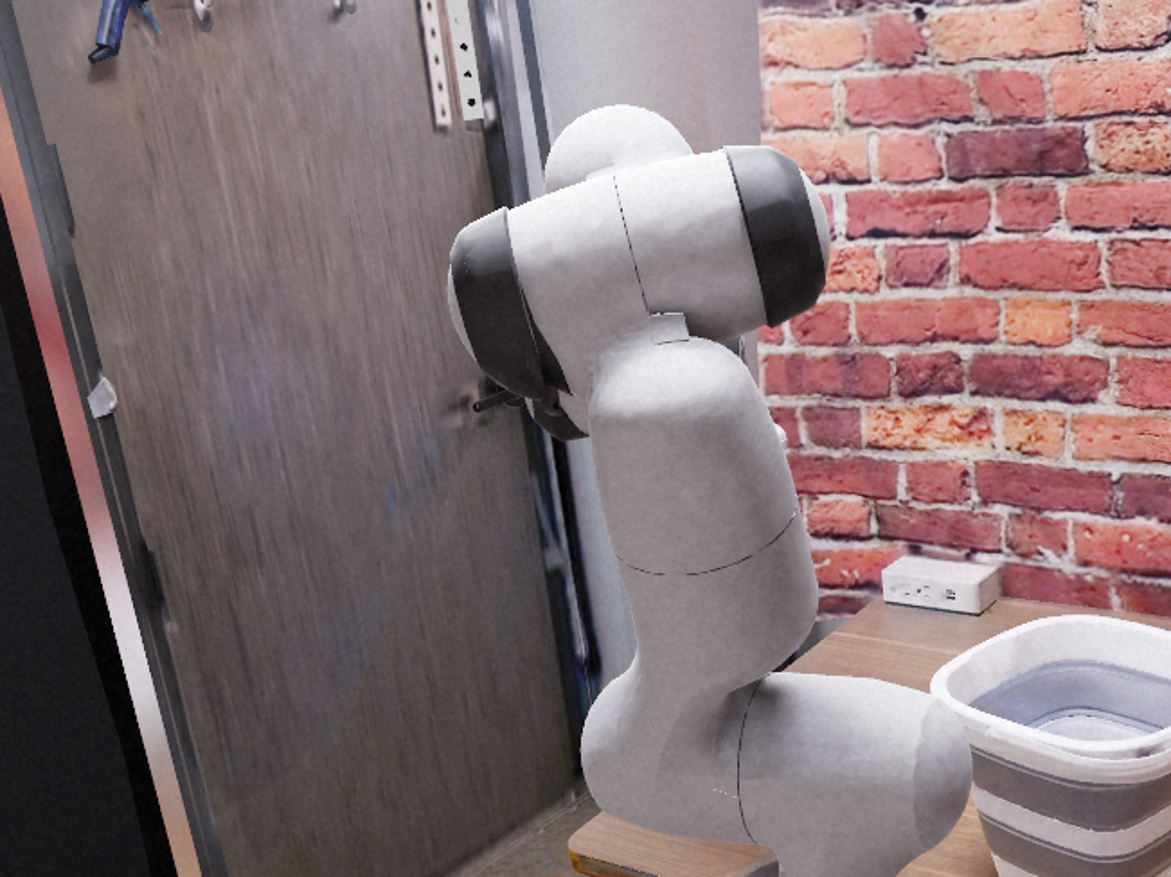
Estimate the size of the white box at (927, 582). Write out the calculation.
True size ≈ 15.6 cm
Edge pixels: (881, 577), (1001, 592)
Size in the image = √((1001 − 881)² + (592 − 577)²) = 121 px
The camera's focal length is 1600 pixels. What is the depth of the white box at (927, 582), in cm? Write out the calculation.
Distance = focal length × true size / size in the image = 1600 × 15.6 / 121 = 206.3 cm
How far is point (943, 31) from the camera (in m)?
1.862
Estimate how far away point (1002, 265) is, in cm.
195.5
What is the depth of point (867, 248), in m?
2.033
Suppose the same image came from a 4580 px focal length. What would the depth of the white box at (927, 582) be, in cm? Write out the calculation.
Distance = focal length × true size / size in the image = 4580 × 15.6 / 121 = 590.5 cm
